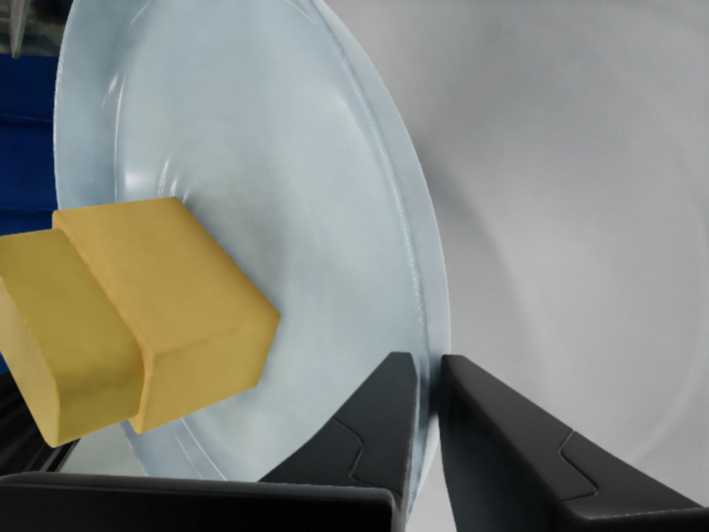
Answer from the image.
> Q: distance between the surface at 589,307 and the yellow block seen at 126,338?
A: 4 cm
B: 14 cm
C: 7 cm
B
> Q: distance between the surface at 584,256 and the surface at 482,508?
A: 22 cm
B: 13 cm
B
> Q: distance between the surface at 98,166 and the surface at 684,79?
A: 30 cm
B: 9 cm
C: 13 cm
D: 20 cm
D
